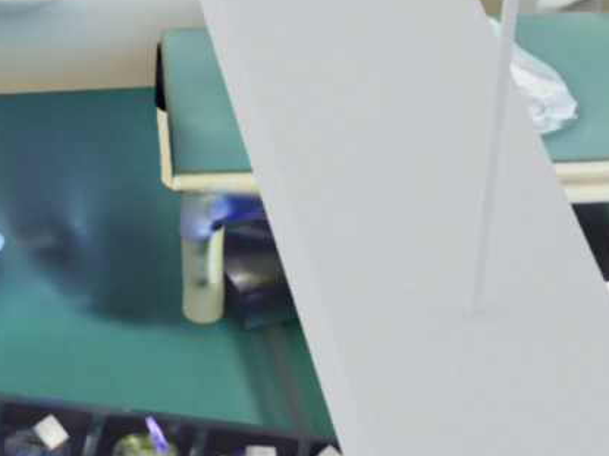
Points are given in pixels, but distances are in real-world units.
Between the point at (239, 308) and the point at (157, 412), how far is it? About 0.14 m.
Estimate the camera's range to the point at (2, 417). About 2.08 m.
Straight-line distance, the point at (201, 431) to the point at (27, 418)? About 0.11 m.
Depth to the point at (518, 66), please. About 2.24 m.
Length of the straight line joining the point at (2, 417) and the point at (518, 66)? About 0.44 m.
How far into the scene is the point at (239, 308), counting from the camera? About 2.19 m.
